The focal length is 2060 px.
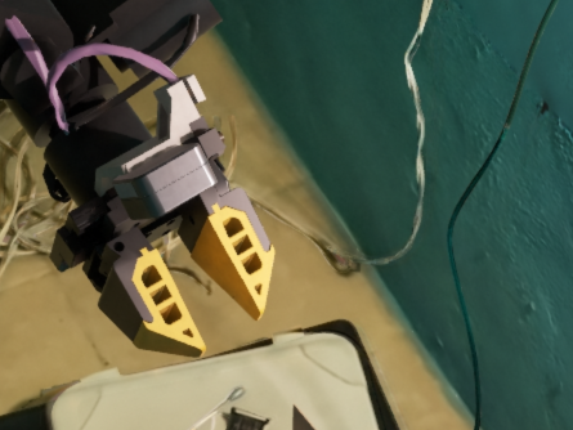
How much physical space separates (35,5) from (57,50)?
27 mm

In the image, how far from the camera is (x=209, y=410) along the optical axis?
1713 mm

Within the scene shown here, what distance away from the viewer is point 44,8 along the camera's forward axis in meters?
1.077

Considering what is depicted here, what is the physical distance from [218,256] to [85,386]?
62.1 centimetres

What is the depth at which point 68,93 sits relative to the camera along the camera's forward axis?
113.2cm

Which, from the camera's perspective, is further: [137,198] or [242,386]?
[242,386]

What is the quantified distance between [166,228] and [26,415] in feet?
2.020

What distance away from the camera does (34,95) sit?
1.102 metres

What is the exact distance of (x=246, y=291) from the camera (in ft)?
3.712

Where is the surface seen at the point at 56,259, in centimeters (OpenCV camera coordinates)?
(-12.8, 2.5, 114.7)

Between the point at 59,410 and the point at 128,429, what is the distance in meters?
0.062

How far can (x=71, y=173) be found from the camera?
3.721 ft

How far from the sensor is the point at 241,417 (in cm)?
167.5

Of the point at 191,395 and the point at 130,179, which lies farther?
the point at 191,395

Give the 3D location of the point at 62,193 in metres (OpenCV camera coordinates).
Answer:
(-0.126, -0.012, 1.163)

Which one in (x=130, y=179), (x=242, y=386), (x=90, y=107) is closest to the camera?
(x=130, y=179)

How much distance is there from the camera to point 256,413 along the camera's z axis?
1.709 metres
